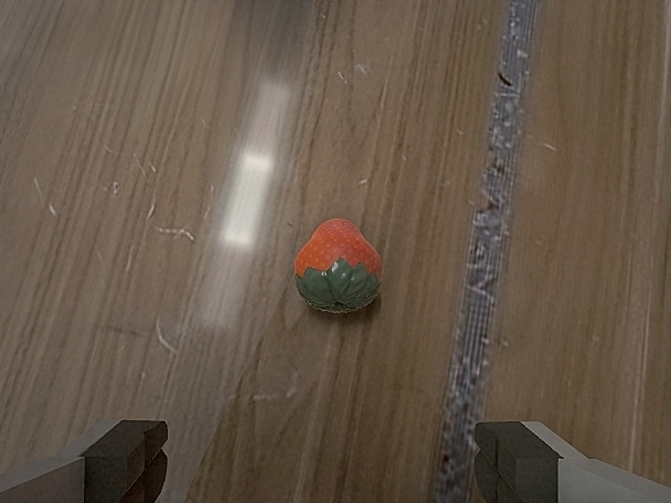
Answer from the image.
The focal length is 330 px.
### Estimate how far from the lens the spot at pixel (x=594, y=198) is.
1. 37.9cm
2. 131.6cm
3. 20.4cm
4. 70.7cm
3

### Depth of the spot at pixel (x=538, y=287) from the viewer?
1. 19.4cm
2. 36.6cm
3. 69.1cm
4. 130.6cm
1

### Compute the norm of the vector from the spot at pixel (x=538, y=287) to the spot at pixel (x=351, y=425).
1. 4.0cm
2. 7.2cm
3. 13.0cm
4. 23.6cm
3

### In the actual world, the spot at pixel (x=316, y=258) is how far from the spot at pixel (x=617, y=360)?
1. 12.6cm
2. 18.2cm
2

